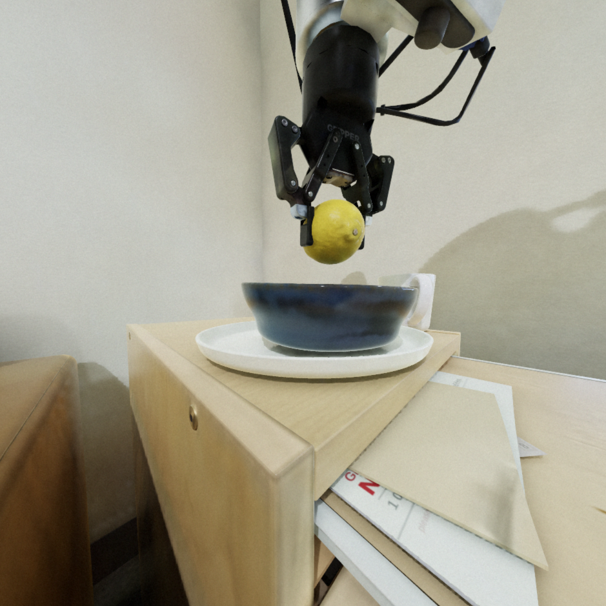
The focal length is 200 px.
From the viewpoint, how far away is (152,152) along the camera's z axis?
649 millimetres

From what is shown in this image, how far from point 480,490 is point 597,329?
1.424 ft

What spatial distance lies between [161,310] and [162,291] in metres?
0.060

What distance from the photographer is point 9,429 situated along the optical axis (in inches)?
5.91

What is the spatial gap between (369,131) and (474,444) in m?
0.283

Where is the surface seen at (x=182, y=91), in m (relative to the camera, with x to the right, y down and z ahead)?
(-0.396, -0.697, 0.709)

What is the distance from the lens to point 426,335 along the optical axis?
0.688ft

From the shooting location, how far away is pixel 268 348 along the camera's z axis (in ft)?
0.671

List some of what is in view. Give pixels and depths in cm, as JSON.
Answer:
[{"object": "flat tan paper", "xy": [466, 456], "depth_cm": 10.2}, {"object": "yellow lemon", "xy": [340, 219], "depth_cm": 19.4}, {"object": "dark blue bowl", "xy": [339, 319], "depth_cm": 14.5}]

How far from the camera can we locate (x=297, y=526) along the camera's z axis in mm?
69

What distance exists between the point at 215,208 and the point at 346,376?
843 mm

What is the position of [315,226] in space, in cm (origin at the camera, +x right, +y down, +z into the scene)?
(1.3, -7.5, 20.3)

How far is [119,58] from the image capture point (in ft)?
1.968

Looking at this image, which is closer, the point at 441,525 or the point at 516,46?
the point at 441,525

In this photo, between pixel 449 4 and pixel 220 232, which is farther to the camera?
pixel 220 232

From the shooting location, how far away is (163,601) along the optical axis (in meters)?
0.225

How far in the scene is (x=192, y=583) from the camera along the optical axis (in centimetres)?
13.3

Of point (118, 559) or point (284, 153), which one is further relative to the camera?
point (118, 559)
